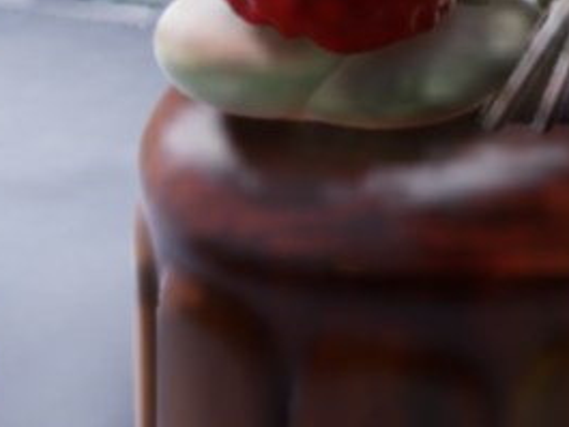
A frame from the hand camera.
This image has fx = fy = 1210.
Measure how far the spot at (237, 181) and the spot at (497, 234) are from each other.
Options: 0.02 meters | 0.04 meters
0.02 meters
Measure how far the spot at (434, 378) and the spot at (389, 252) are from each other.
0.01 meters
Measure how far the spot at (348, 43) and the chocolate cake at (366, 284) are from each other.
Options: 0.02 meters | 0.06 meters | 0.03 meters
0.02 meters
Measure how far the spot at (394, 370) and the spot at (533, 355) are from each other.
0.01 meters
I'd like the distance from the camera to the chocolate cake at (366, 284).
Options: 0.17 meters | 0.08 meters
0.08 meters
Compute the depth of the spot at (497, 234) in camera coordinates.
Options: 0.08 meters | 0.05 meters
0.08 meters
please estimate depth for the spot at (533, 355)
Options: 0.08 meters | 0.05 meters
0.08 meters
